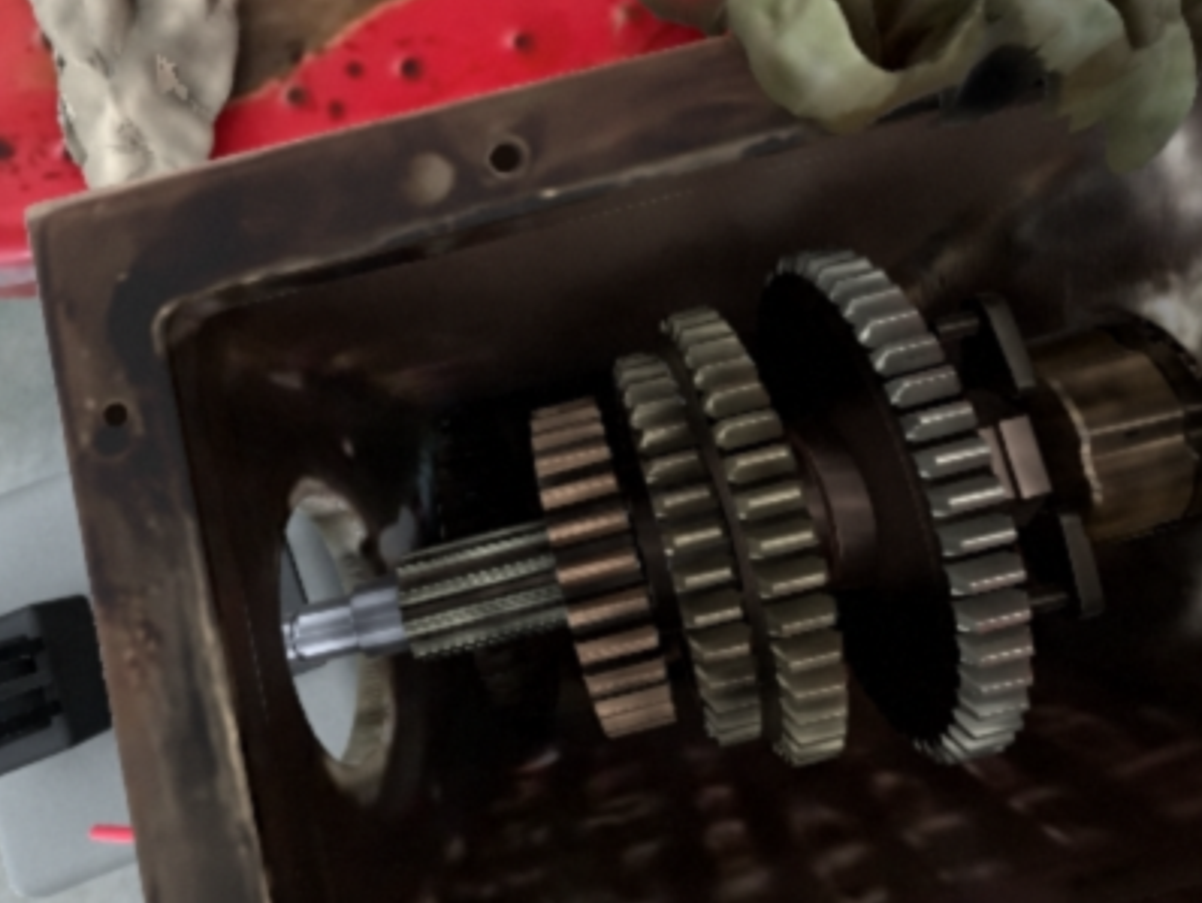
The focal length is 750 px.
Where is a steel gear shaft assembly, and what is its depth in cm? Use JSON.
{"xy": [738, 457], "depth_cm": 22.3}
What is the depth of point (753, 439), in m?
0.23
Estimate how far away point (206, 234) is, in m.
0.20
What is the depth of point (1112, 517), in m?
0.27
